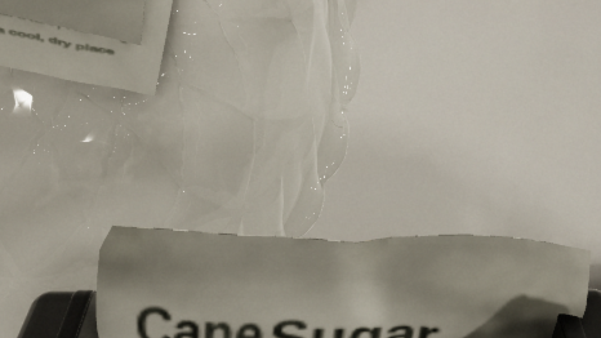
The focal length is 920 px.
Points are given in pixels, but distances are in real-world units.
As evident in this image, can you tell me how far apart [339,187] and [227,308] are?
11.6 centimetres

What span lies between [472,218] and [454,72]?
0.037m

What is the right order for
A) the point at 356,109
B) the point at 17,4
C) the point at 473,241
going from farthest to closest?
1. the point at 356,109
2. the point at 17,4
3. the point at 473,241

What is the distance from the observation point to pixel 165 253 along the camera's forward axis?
90mm

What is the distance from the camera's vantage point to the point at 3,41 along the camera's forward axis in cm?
18.5

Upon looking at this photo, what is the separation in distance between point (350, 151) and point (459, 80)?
0.029 metres

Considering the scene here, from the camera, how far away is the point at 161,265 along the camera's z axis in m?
0.091

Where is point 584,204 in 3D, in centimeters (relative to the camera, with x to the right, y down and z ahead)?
(6.5, 0.8, 20.8)

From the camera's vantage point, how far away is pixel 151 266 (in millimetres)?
91

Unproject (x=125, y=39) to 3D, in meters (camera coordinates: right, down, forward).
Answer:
(-0.034, -0.025, 0.180)

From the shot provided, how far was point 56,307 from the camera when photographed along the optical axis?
0.301ft

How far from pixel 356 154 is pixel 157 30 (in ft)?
0.168

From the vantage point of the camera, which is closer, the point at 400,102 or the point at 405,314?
the point at 405,314

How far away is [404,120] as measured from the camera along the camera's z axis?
19.9 cm

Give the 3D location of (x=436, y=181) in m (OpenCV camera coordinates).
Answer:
(0.031, 0.003, 0.206)

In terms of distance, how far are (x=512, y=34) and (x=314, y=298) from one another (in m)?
0.112

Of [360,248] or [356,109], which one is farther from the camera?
[356,109]

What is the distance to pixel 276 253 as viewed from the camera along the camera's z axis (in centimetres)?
9.0

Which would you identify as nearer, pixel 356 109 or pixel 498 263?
pixel 498 263

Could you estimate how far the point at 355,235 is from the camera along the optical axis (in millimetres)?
213

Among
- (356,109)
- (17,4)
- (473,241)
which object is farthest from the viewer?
(356,109)

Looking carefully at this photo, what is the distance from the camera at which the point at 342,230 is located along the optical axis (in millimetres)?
213
